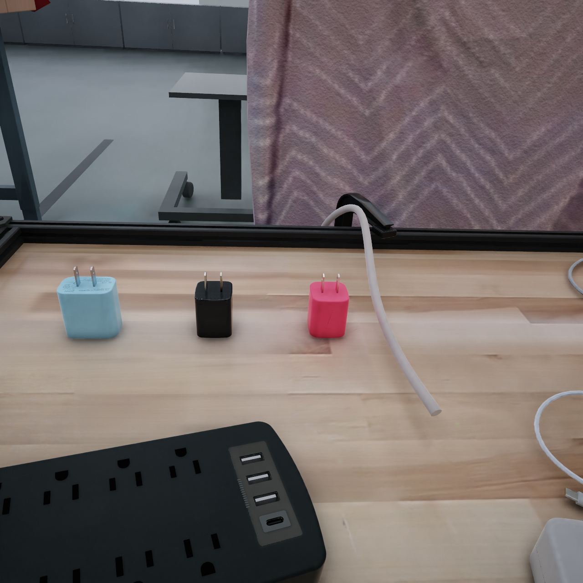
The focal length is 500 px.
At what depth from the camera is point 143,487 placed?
0.25 metres

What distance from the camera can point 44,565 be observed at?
21.6 centimetres

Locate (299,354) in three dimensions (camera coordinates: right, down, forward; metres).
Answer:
(0.007, 0.051, 0.410)

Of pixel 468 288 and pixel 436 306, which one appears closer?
pixel 436 306

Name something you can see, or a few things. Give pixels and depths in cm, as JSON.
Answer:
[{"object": "white usb cable", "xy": [575, 392], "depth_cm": 32.9}, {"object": "light blue usb charger plug", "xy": [96, 297], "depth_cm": 39.3}, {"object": "pink usb charger plug", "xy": [321, 317], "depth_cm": 41.7}, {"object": "black usb charger plug", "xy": [216, 305], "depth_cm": 40.5}]

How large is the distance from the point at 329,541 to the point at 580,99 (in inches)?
44.11

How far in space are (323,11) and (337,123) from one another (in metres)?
0.20

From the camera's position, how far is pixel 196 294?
408 millimetres

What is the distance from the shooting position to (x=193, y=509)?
0.25 meters

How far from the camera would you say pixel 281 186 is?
3.549 ft

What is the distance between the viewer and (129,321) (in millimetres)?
438

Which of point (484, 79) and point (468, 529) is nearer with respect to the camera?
point (468, 529)

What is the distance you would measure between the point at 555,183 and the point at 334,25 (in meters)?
0.60

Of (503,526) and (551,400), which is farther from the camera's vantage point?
(551,400)

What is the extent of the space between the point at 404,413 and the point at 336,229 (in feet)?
0.91

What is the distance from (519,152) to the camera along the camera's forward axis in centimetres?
107.7

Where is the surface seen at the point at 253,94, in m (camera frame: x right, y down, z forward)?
(-0.078, -0.398, 1.016)

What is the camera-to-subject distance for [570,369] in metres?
0.41
